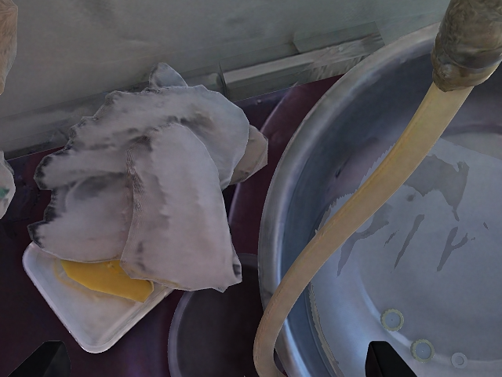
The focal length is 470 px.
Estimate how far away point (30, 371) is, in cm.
9.8
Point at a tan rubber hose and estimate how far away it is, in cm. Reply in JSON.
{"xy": [283, 301], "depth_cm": 31.0}
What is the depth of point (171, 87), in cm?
38.8
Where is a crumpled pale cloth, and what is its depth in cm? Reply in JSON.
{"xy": [165, 159], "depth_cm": 35.8}
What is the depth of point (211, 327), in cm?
38.8
